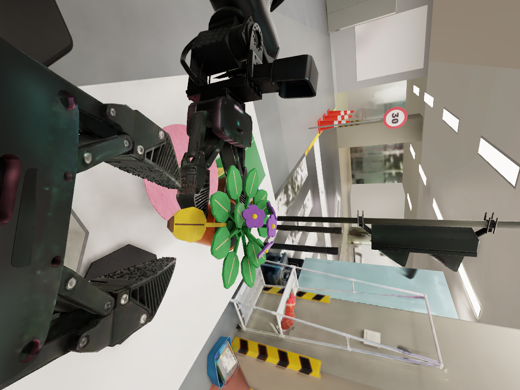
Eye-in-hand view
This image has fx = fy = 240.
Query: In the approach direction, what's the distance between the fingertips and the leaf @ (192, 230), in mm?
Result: 39 mm.
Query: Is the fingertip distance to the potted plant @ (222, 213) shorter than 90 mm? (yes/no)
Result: Yes.
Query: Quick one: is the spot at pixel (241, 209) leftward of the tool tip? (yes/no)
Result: No.
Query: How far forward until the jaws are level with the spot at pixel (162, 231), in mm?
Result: 274 mm.
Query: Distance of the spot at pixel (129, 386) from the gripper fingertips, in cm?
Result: 40.7 cm.
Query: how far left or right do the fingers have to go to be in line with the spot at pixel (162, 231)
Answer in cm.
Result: Left 15.8 cm.
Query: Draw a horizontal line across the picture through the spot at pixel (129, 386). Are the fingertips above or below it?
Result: Above.
